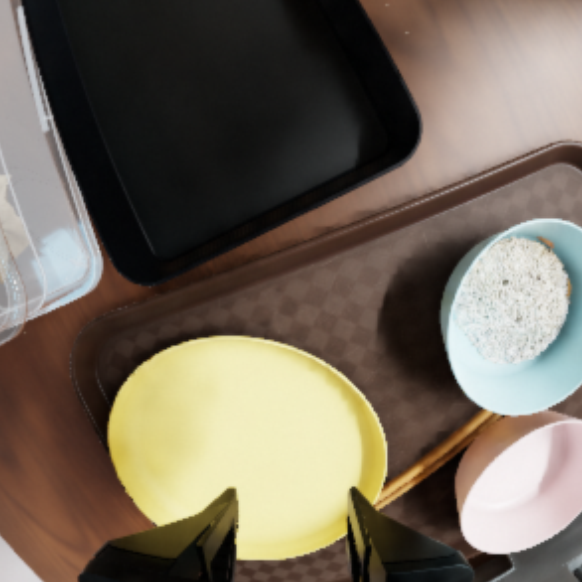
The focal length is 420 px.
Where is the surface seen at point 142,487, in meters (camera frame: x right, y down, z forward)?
(-0.110, 0.150, 0.281)

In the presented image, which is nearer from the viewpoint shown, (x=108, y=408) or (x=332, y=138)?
(x=332, y=138)

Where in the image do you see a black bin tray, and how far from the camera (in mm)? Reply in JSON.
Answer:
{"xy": [213, 118], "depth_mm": 240}

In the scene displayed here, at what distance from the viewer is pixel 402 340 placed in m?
0.265

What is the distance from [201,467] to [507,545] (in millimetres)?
235

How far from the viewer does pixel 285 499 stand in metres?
0.289

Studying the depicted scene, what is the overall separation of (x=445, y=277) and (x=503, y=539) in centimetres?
21.6

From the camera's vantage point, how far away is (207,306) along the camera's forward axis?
263 millimetres

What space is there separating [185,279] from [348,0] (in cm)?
19.5

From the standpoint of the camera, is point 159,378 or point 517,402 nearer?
point 517,402

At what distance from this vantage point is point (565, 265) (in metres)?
0.242

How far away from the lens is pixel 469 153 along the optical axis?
0.244 meters

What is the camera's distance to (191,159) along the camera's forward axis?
0.246 m

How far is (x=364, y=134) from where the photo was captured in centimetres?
24.0

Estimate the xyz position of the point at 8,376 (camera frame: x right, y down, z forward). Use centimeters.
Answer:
(-22.5, 7.9, 28.5)

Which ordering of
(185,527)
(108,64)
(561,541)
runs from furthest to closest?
(561,541) → (108,64) → (185,527)

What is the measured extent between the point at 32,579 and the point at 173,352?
0.363 metres

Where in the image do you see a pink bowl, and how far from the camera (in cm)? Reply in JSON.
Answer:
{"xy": [543, 471], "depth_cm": 28.5}

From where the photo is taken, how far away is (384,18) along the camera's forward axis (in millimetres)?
226
